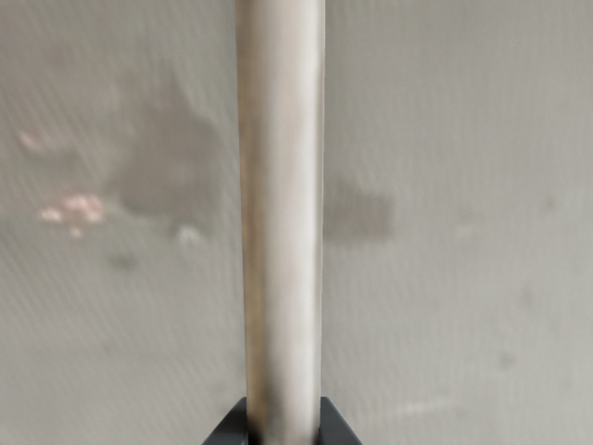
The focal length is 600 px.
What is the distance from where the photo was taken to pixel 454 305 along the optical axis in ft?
0.516

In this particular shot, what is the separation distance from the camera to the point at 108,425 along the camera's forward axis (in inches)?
6.55

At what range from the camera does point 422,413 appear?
0.544 ft

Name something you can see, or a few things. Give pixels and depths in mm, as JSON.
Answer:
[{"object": "metal tube", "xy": [280, 35], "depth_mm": 84}]

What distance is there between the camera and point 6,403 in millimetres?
164

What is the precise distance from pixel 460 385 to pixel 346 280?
1.72 inches

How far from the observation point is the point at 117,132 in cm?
14.5

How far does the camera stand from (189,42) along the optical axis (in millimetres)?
139

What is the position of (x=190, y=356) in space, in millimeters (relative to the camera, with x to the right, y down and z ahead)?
(-28, 36, 161)

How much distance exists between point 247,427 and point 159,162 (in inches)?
2.72

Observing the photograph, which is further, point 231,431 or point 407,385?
point 407,385

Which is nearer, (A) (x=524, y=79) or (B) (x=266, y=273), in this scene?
(B) (x=266, y=273)

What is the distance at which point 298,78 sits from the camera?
8.6 cm

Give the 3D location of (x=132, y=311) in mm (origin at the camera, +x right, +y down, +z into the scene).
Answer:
(-43, 23, 157)

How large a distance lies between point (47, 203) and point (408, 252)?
9.1cm

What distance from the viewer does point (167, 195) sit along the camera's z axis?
0.149 meters

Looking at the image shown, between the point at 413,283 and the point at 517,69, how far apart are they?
5.7cm
